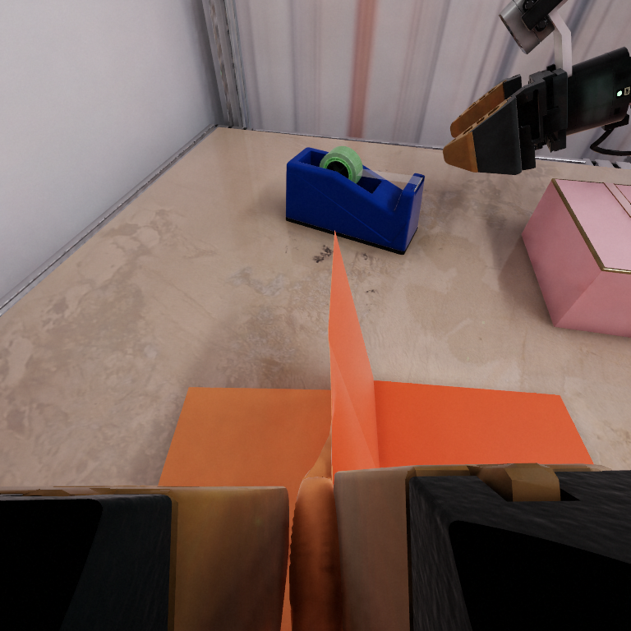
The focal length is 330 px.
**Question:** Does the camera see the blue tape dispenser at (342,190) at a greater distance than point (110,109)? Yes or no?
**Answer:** No

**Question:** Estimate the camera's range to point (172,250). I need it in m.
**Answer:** 0.373

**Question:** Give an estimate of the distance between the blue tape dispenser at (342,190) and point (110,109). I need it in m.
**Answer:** 0.342

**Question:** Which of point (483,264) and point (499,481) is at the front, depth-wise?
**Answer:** point (499,481)

